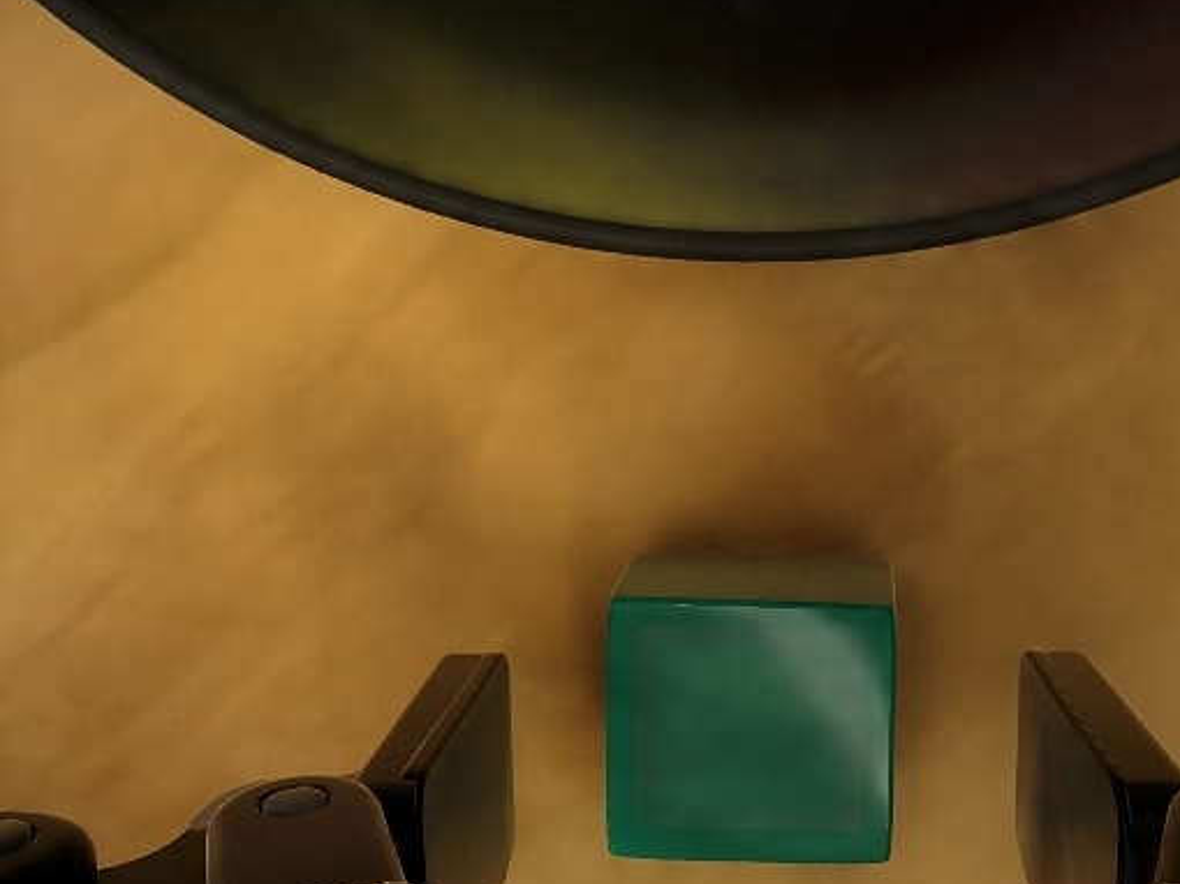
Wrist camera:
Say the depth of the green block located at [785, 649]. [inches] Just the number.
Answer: 5.9
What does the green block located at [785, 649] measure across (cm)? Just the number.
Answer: 3.4
